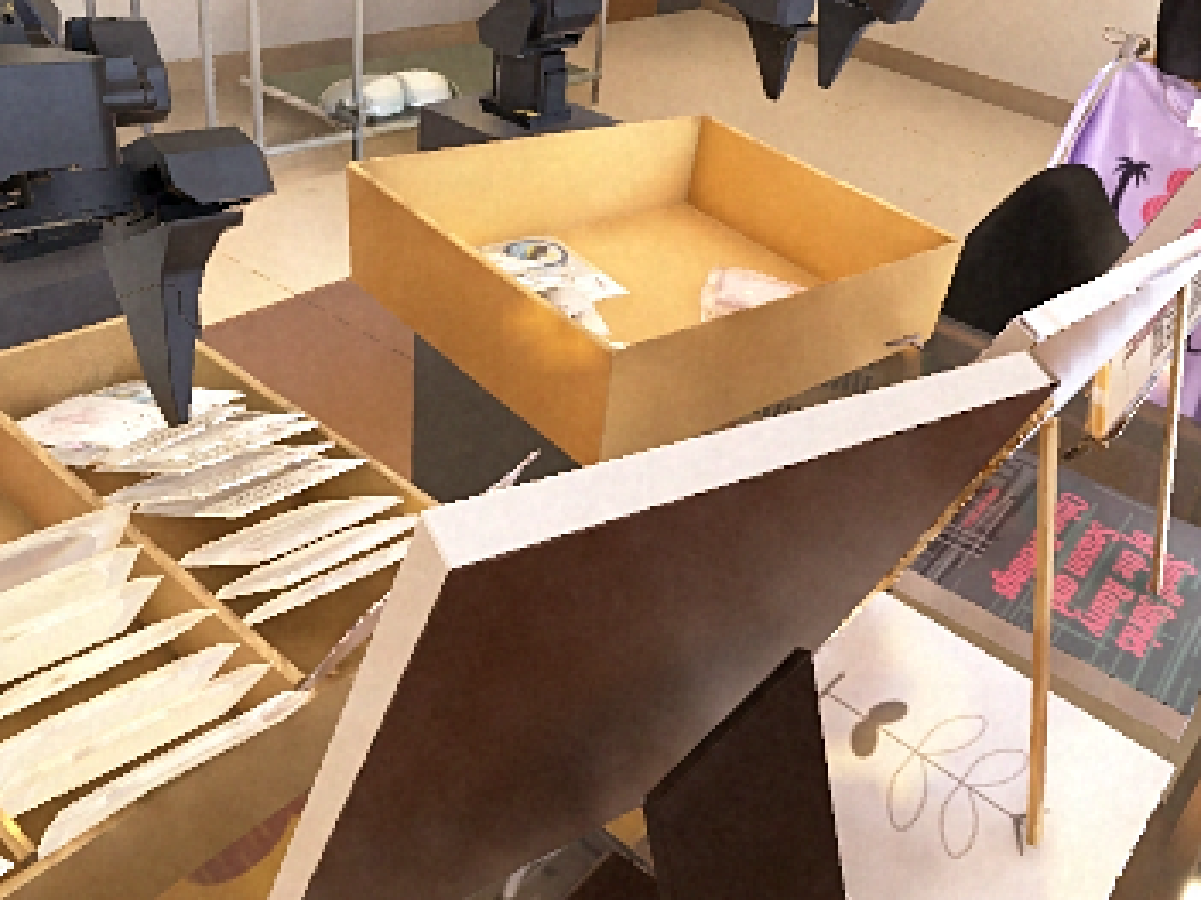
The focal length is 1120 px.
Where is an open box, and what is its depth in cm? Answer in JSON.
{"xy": [665, 203], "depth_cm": 91.0}
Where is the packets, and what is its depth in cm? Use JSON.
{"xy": [224, 443], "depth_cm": 47.6}
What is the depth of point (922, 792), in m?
0.419
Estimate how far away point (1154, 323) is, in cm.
68.3
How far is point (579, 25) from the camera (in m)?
1.023
